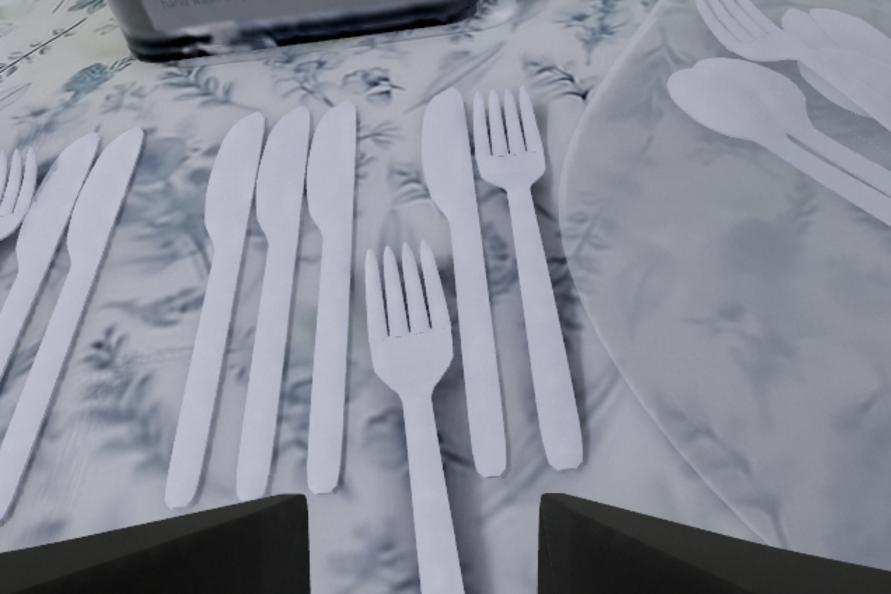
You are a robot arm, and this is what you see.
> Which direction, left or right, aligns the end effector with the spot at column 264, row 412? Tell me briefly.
Hmm, left.
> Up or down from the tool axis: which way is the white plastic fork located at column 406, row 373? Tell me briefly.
Shift down.
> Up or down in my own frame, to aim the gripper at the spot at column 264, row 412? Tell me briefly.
Shift down.
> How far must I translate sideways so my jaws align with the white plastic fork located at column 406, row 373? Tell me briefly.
Probably 0.9 cm left.
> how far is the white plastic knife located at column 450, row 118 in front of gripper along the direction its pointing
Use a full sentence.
The white plastic knife located at column 450, row 118 is 20.6 cm ahead.
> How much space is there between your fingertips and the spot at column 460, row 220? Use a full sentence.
The fingertips are 16.7 cm from the spot at column 460, row 220.
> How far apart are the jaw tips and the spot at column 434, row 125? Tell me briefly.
Looks like 21.4 cm.
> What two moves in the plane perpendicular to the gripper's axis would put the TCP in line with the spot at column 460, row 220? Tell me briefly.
Move 0.7 cm right and 2.8 cm up.
